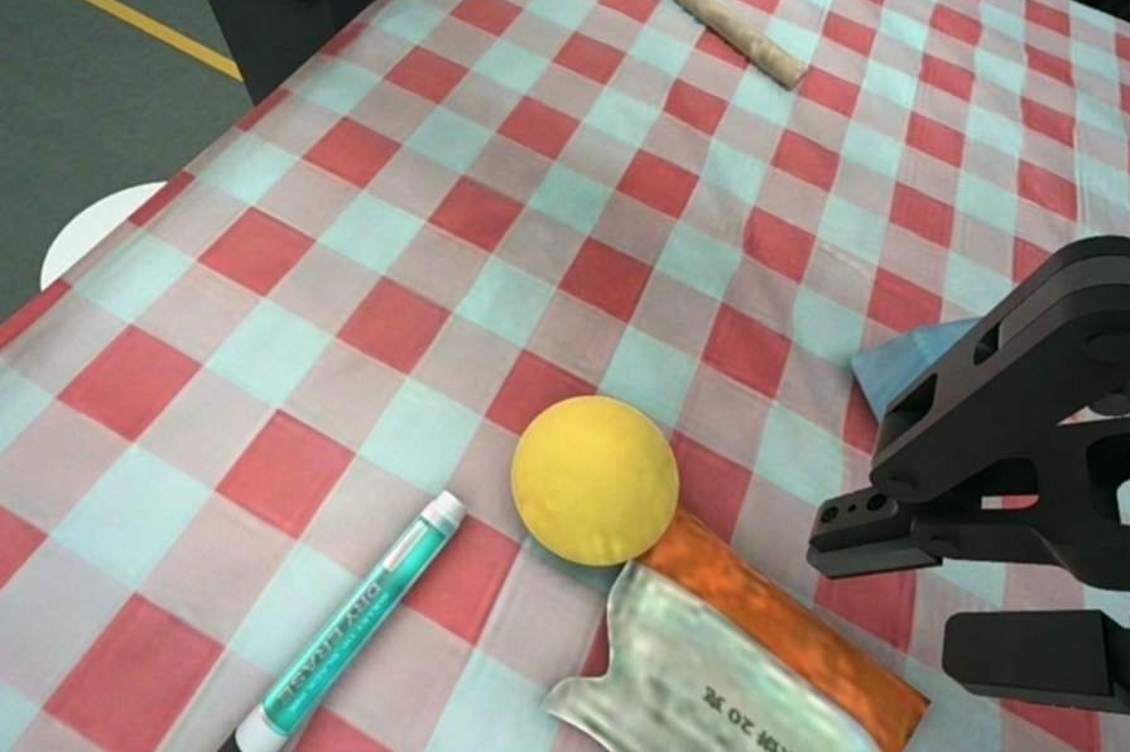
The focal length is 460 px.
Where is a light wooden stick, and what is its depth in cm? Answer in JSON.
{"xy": [760, 46], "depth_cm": 32.8}
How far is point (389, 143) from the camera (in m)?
0.268
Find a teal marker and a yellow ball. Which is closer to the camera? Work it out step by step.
Teal marker: at (413, 560), depth ≈ 17.1 cm
Yellow ball: at (590, 457), depth ≈ 14.9 cm
Depths: 14.9 < 17.1
Closer: yellow ball
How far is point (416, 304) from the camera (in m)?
0.229
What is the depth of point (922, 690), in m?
0.187
